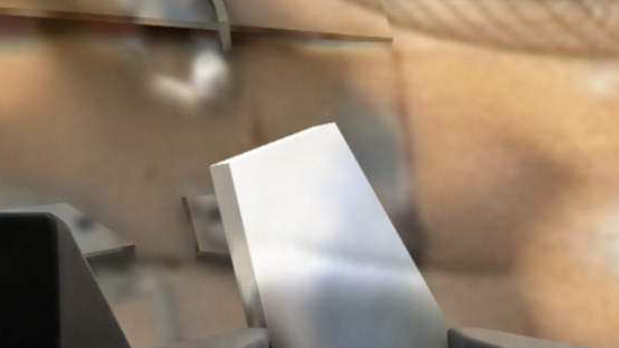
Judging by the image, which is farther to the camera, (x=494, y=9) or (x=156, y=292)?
(x=494, y=9)

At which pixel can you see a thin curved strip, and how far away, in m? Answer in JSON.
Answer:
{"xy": [224, 30], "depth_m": 0.290}

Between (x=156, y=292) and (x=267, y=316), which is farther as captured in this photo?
(x=156, y=292)

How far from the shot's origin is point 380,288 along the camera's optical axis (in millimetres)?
114

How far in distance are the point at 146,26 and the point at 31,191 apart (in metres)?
0.072

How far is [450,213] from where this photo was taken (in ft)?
0.885

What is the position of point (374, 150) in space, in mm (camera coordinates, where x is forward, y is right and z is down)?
(280, 21, -8)

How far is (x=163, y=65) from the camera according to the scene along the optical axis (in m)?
0.294

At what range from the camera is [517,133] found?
0.286 m

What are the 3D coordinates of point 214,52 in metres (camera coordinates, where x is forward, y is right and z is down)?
(0.298, -0.032, -0.041)

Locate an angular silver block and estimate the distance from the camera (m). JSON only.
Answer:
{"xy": [282, 200], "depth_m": 0.120}

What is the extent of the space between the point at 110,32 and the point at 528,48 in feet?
0.472

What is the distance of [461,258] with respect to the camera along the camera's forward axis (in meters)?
0.262

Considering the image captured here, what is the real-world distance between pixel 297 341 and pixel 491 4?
0.748 ft

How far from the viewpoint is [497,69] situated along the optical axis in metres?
0.299

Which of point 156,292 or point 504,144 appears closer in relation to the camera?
point 156,292

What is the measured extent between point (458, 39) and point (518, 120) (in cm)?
3.7

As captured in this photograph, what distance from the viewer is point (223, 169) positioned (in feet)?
0.416

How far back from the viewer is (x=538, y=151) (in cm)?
28.2
